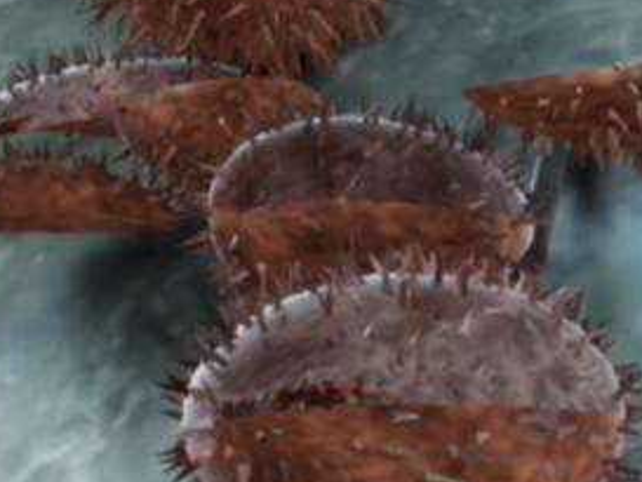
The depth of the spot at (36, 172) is 7.5 in.
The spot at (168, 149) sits 7.3 in from the camera.
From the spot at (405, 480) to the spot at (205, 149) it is 2.3 in.
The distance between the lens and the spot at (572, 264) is 7.4 in.
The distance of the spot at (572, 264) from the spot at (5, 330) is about 2.5 in.
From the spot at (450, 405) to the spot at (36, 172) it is 2.8 in.
